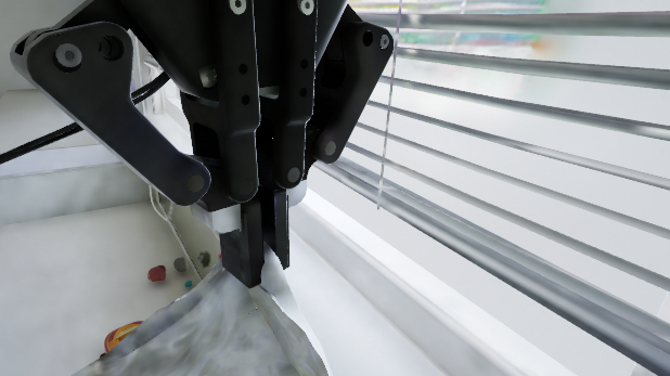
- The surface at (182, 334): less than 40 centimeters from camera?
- yes
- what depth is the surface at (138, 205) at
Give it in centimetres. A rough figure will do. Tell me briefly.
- The surface at (138, 205) sits about 124 centimeters away.
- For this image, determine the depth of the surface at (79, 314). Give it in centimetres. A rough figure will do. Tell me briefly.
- Somewhere near 77 centimeters.
